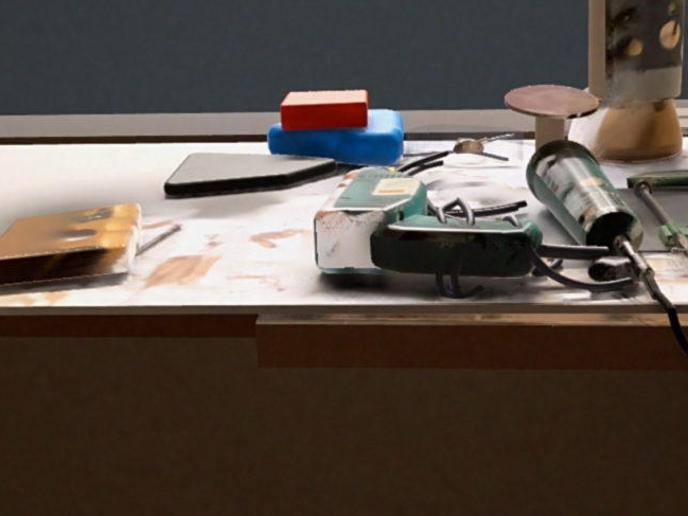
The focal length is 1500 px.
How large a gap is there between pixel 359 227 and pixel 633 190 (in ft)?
1.146

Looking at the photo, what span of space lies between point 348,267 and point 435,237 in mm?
87

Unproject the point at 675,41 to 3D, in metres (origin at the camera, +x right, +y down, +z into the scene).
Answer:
(0.361, -0.235, 1.634)

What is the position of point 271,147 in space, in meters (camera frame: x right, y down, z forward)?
(-0.082, -0.126, 1.710)

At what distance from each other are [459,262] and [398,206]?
83 millimetres

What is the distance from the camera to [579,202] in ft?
4.441

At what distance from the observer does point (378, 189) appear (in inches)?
53.78

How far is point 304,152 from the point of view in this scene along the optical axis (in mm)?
1694

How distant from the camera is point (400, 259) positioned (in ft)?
4.237

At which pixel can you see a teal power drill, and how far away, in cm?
(373, 209), 130.7 cm

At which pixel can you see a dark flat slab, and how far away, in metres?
[270, 173], 1.610 metres

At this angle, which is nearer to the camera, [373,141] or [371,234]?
[371,234]

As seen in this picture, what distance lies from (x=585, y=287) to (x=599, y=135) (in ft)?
1.466

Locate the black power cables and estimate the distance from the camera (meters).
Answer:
(611, 272), 1.267 meters

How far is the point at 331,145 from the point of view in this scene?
168.0 centimetres

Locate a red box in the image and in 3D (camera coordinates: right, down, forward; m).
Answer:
(351, 102), at (0.008, -0.174, 1.679)

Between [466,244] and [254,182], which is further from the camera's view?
[254,182]

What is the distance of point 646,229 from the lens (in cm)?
141.8

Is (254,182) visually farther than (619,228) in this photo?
Yes

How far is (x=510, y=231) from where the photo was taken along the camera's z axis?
4.179 feet

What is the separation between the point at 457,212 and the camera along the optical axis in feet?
4.823

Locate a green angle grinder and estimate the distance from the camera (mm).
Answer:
(582, 185), 1375 mm
